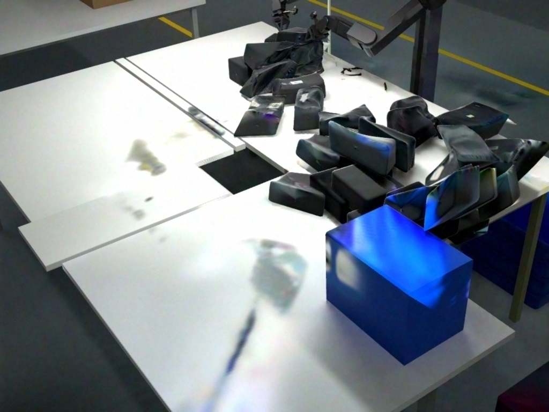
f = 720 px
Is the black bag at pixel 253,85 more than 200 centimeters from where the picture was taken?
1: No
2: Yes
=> 2: Yes
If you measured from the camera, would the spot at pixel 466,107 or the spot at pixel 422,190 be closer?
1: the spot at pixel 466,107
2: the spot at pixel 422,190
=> 2: the spot at pixel 422,190
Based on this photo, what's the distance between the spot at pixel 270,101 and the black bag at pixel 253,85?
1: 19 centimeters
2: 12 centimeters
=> 1: 19 centimeters
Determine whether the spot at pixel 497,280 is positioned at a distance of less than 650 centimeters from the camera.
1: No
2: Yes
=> 2: Yes
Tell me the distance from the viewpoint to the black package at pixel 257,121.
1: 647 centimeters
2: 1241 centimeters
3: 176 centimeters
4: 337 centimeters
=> 4: 337 centimeters
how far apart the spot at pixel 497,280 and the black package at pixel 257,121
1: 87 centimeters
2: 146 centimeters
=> 2: 146 centimeters
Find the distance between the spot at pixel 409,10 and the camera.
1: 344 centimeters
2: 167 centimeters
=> 1: 344 centimeters
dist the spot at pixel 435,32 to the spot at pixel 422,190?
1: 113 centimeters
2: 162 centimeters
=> 2: 162 centimeters
